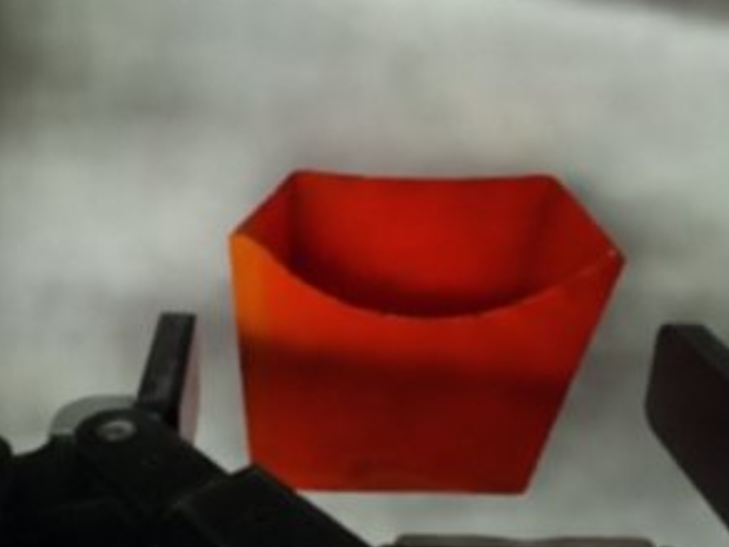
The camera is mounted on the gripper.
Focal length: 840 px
1. Can the hand, opened 30 millimetres, get around the red fry box near 338,283?
1: Yes
2: No
2
2. For this image, determine the depth of the red fry box near 338,283.
1: 77 millimetres
2: 49 millimetres
3: 193 millimetres
4: 122 millimetres
3
